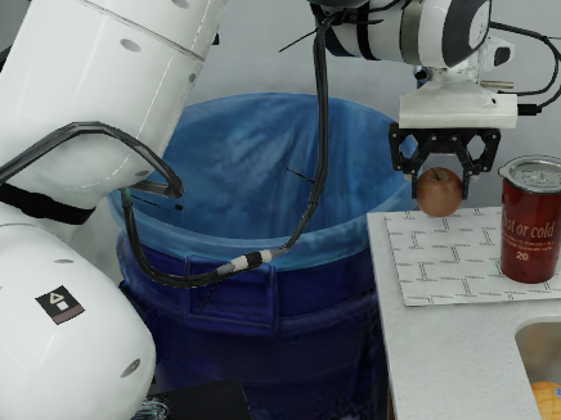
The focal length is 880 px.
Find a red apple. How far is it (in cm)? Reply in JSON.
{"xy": [435, 181], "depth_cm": 115.0}
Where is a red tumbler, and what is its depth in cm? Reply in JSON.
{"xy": [524, 235], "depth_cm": 106.6}
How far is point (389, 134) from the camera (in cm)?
111.5
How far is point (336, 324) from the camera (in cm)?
141.3
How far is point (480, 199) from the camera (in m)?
1.741
